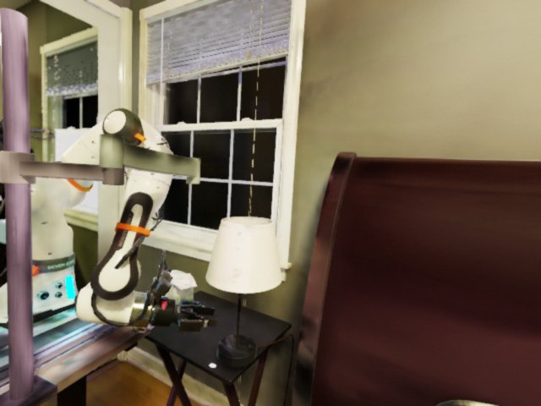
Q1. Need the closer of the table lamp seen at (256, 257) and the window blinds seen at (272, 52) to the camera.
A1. the table lamp

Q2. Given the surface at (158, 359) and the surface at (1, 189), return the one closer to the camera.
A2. the surface at (1, 189)

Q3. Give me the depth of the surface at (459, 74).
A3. about 33.5 inches

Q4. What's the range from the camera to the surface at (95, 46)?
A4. about 56.8 inches

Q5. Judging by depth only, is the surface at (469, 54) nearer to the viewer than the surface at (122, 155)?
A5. no

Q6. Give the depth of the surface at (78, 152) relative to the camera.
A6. about 31.6 inches

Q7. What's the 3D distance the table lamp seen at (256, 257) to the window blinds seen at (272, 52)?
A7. about 34.5 inches

